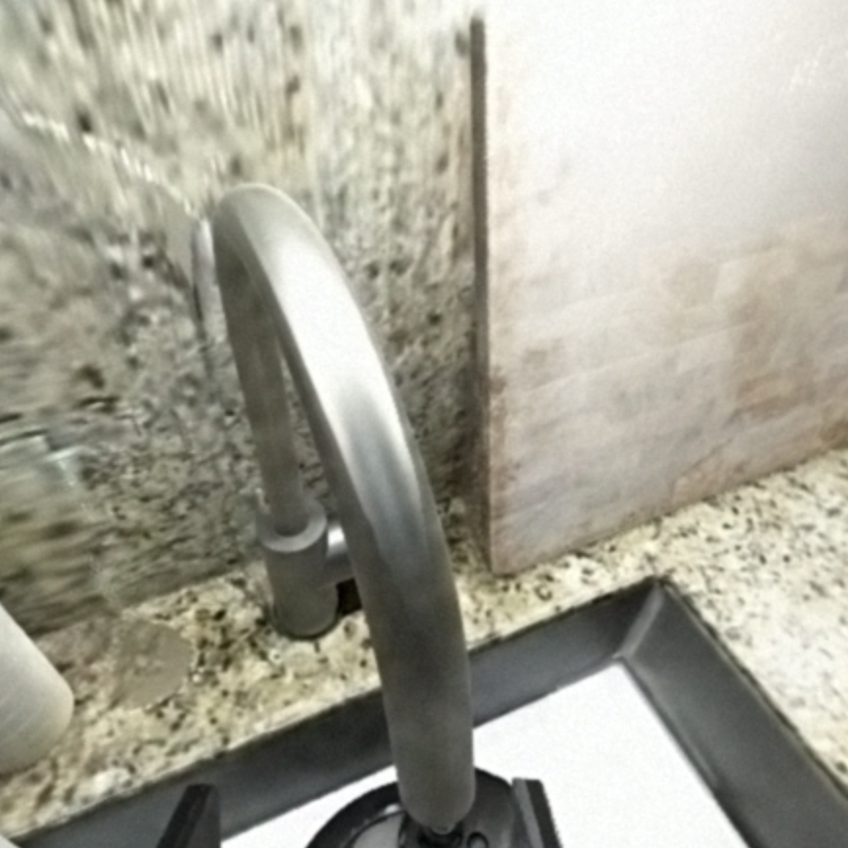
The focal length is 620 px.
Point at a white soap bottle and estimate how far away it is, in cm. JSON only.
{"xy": [14, 702], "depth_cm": 34.8}
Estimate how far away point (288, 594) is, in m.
0.410
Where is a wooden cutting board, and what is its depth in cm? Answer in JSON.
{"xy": [708, 331], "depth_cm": 42.9}
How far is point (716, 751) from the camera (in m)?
0.478
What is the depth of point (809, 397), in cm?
51.1
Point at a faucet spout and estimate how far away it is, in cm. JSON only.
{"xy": [424, 620], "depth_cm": 13.3}
